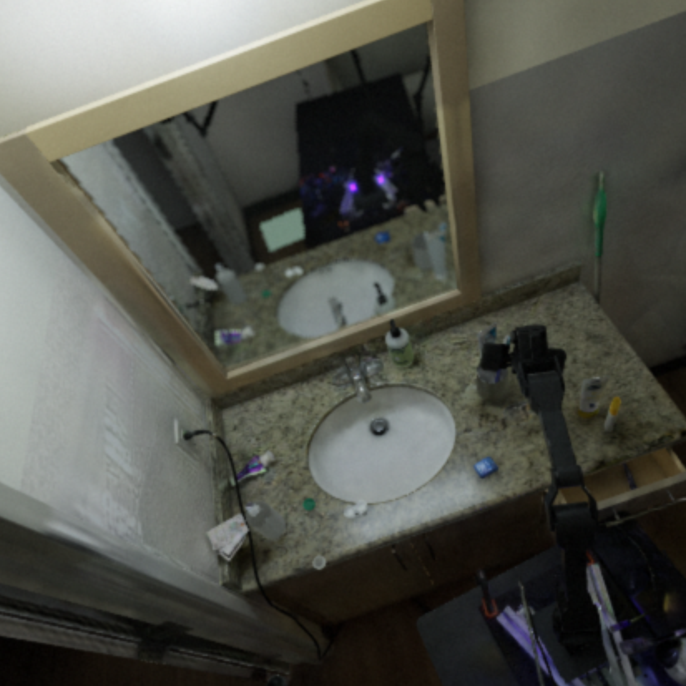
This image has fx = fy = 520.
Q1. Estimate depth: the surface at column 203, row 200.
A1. Around 109.6 cm.

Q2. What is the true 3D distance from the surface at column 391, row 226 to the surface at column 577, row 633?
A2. Around 97.6 cm.

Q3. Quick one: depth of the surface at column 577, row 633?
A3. Around 101.2 cm.

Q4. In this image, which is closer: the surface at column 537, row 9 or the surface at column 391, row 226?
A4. The surface at column 537, row 9.

